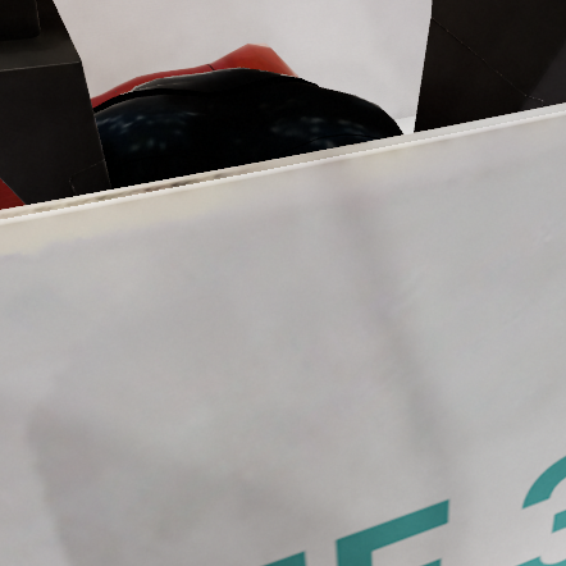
range to the point at column 336, row 332:
0.13 m.
the point at column 302, row 313 depth from viewpoint:
0.12 m.
the point at column 91, row 263 depth estimate:
0.11 m.
the point at column 185, row 466 depth (from camera):
0.13 m.
the point at column 331, row 506 depth value:
0.15 m.
